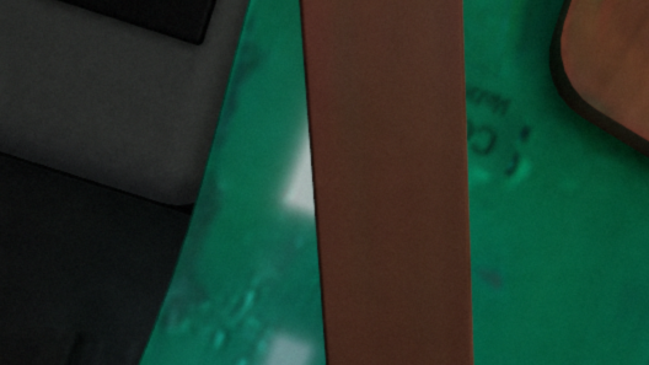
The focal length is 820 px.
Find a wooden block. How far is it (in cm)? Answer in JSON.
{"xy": [364, 79], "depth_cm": 7.7}
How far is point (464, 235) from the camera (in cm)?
8.1
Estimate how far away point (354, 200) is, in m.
0.080
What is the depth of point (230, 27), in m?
0.702
